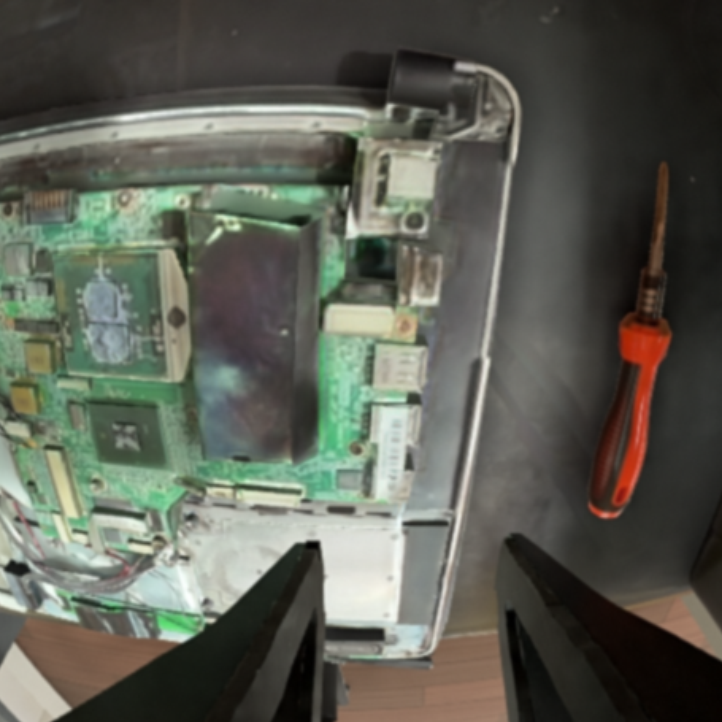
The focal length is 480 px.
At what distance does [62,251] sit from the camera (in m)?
0.125

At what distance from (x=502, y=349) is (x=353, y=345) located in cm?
5.3

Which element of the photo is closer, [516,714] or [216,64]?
[516,714]

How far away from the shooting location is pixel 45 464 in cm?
15.3

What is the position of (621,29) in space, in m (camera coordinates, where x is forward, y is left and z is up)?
(0.115, -0.082, 0.111)

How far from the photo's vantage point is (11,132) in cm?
12.1

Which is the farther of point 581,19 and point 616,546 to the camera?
point 616,546

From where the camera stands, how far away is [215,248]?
0.114 meters

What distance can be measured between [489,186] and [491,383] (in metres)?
0.066

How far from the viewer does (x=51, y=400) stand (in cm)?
14.3

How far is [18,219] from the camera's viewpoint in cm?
12.1

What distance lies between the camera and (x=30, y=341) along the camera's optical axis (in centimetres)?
13.3

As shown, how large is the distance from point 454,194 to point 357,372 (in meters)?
0.058

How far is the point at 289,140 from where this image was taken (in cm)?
12.4

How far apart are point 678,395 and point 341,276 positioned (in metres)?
0.139

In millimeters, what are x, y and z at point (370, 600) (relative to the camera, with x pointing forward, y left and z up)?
(182, -3, -99)
